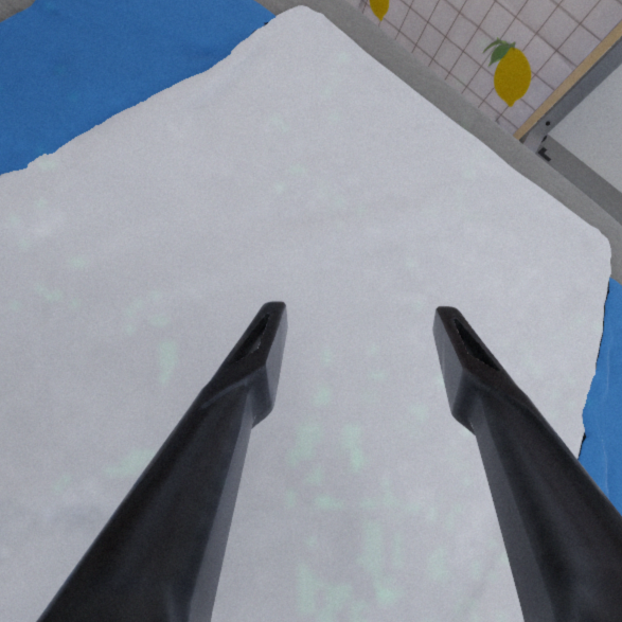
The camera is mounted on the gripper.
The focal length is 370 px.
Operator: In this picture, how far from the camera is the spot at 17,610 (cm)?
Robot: Roughly 15.4 cm.
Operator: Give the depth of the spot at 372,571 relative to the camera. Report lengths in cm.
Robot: 17.1 cm.
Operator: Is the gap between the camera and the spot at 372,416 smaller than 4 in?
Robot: no
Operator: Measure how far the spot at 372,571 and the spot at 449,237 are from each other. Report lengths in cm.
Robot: That's roughly 18.8 cm.
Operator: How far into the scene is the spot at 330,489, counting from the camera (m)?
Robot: The camera is 0.175 m from the spot at 330,489.
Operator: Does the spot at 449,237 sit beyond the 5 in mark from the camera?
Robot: yes
